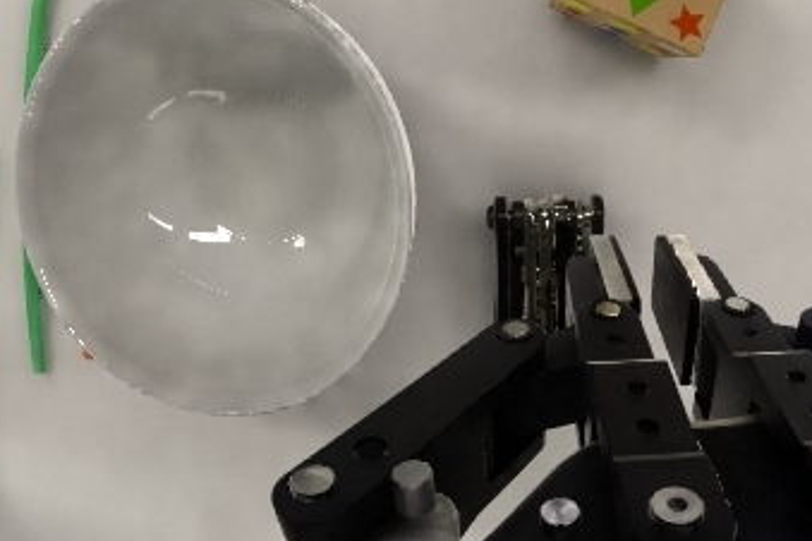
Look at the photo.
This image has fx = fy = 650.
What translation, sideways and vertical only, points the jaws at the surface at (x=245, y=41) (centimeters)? 13.6 cm left and 5.4 cm up
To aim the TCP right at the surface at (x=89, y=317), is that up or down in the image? down
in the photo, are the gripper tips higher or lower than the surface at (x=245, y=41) lower
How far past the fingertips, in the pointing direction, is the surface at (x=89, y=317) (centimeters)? around 3.1 cm
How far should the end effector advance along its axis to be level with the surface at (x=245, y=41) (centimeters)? around 9.7 cm
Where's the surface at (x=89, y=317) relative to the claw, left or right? left
